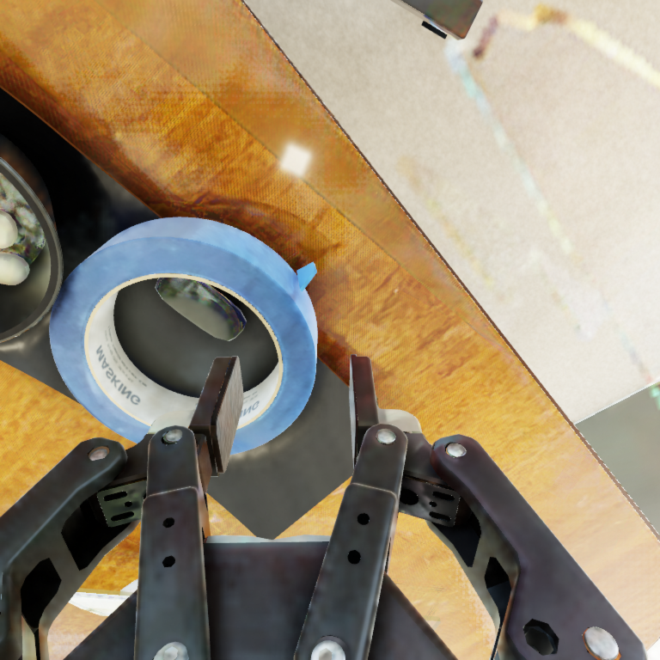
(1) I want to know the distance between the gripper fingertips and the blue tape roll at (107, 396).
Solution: About 8.9 cm.
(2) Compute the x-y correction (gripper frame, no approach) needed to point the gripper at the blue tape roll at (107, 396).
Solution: Left: 8.3 cm; down: 2.6 cm.
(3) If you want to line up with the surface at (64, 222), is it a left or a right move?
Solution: Left.
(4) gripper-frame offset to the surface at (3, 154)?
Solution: Left: 8.8 cm; up: 7.5 cm; forward: 1.3 cm.
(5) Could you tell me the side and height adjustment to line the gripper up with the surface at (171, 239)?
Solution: Left: 4.4 cm; up: 4.5 cm.
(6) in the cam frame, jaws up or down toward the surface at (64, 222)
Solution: Up.
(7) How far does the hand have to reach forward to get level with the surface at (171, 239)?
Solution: About 2.0 cm.
